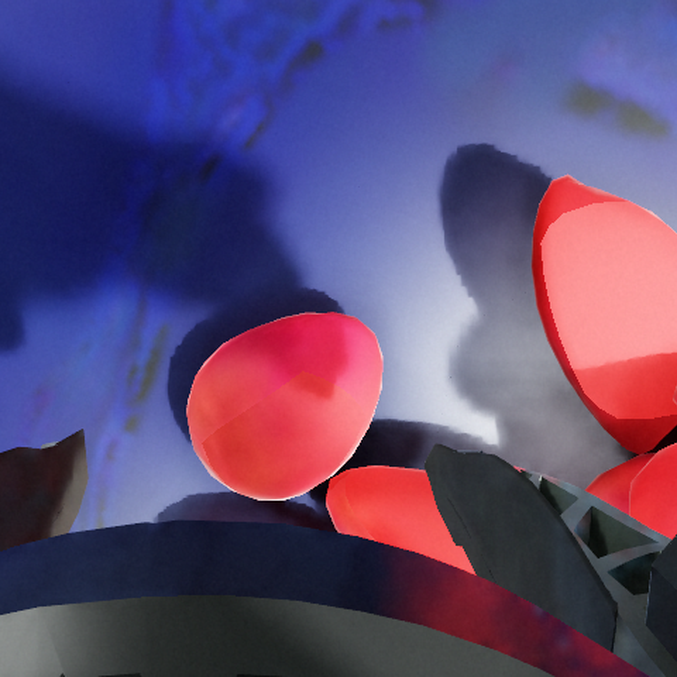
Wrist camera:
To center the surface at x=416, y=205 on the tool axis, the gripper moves 42 mm to the right and 59 mm up.
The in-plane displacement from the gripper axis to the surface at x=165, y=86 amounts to 32 mm to the left and 92 mm up.
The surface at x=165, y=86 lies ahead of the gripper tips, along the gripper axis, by 60 mm.
